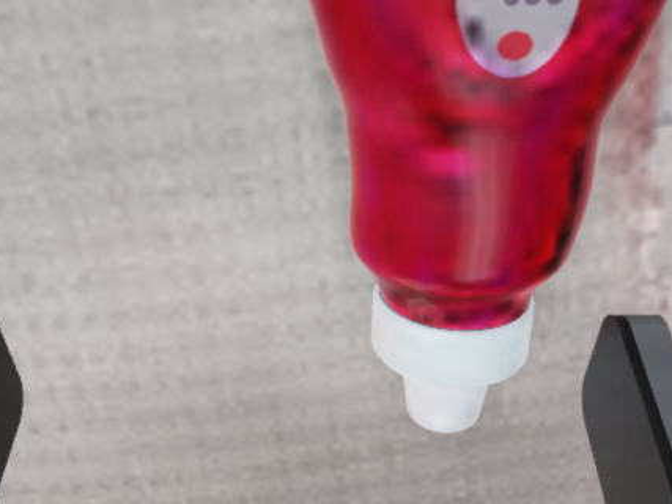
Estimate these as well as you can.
- Compare the depth of the spot at x=419, y=366 and the spot at x=397, y=148. Which is farther?
- the spot at x=419, y=366
- Could you estimate how far the spot at x=612, y=49 is from the camera? (in centimetres)
- approximately 15.1 centimeters
- What's the distance to the spot at x=461, y=8 from the camera position? (in centimetres)
- approximately 14.3 centimeters
- Let me check the distance from the spot at x=397, y=148 to the spot at x=419, y=366. (in centimetres)
- approximately 5.1 centimeters
- Straight-line distance, the spot at x=430, y=40 to the spot at x=612, y=49? (in centimetres)
- approximately 3.4 centimeters
- Tell me the distance from the viewpoint to the spot at x=369, y=144. (in centimetres)
- approximately 16.5 centimeters
- Kindly provide the distance between the spot at x=567, y=101 and the spot at x=369, y=144. (in centimetres)
- approximately 3.8 centimeters
